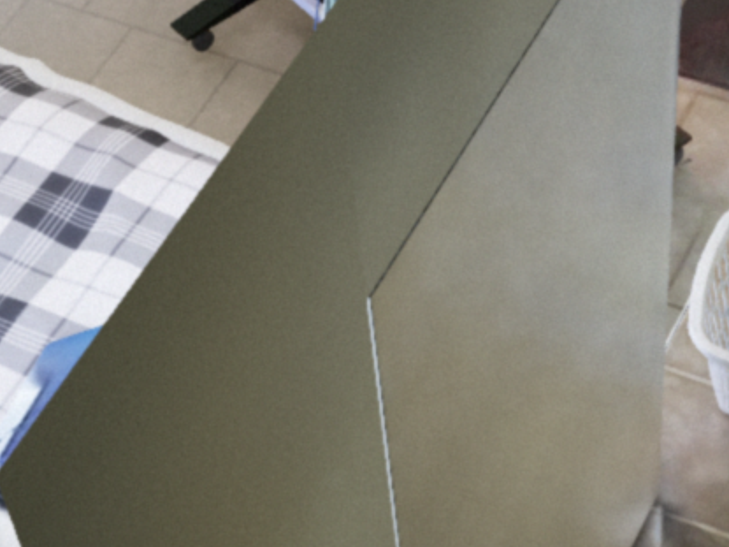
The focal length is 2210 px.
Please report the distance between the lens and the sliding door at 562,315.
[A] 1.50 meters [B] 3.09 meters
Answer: B
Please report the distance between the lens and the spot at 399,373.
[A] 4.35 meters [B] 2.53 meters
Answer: B
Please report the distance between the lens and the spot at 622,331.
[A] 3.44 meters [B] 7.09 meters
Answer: A
